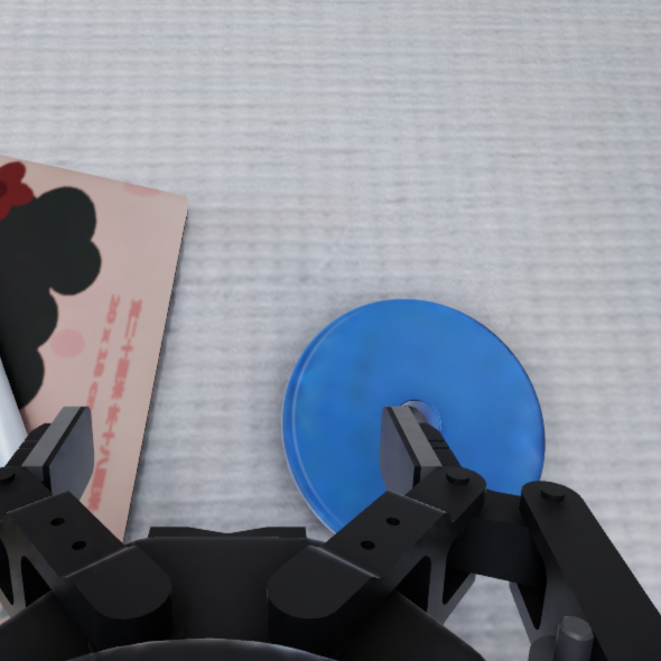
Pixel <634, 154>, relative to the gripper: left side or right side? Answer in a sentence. To line up with pixel <634, 154>, the gripper must shift right.
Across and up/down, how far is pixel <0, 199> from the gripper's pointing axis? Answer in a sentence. Aligning the claw with pixel <0, 199> in the gripper's frame takes 10.7 cm to the left and 5.8 cm up.
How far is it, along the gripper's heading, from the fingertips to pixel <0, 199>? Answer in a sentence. Depth-wise, along the approach, pixel <0, 199> lies in front of the fingers by 10.5 cm.
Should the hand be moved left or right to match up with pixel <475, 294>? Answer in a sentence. To grasp pixel <475, 294>, the jaws have to slide right.
